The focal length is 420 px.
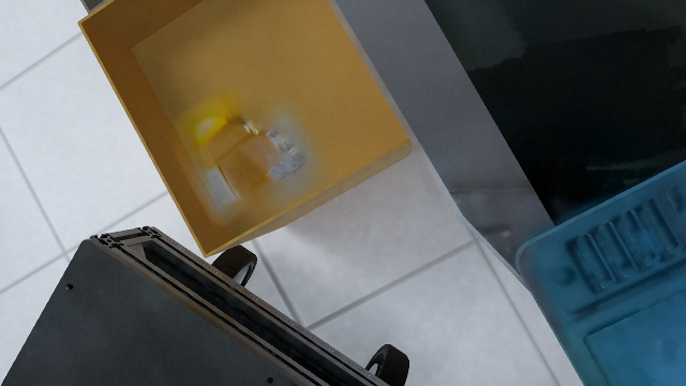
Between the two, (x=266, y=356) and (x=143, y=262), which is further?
(x=143, y=262)

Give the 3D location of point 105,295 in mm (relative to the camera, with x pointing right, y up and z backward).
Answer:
(-271, -117, -475)

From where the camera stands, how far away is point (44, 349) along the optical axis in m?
0.486

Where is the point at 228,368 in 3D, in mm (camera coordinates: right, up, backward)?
(-126, -193, -458)

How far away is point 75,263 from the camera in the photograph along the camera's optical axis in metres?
0.478

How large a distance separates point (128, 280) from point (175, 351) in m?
0.096

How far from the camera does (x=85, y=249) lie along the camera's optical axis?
1.562ft

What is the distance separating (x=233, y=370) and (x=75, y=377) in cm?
19.1

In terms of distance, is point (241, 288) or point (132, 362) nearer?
point (132, 362)

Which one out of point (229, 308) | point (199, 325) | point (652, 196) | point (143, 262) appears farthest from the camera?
point (229, 308)

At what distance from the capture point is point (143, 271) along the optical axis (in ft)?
1.574

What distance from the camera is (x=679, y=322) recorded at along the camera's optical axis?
114 mm

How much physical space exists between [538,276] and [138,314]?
0.469m

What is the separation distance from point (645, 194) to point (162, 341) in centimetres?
48.5

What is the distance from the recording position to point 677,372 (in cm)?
11.5

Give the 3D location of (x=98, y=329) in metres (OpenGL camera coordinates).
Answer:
(-0.281, -0.157, -0.477)

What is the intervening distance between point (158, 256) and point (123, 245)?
0.230 feet

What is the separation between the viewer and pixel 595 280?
0.114m

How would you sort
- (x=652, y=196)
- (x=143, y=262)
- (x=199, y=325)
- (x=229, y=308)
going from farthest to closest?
(x=229, y=308)
(x=143, y=262)
(x=199, y=325)
(x=652, y=196)

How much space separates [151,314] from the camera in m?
0.468

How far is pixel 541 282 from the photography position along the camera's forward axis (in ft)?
0.381

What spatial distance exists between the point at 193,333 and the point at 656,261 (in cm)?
45.2
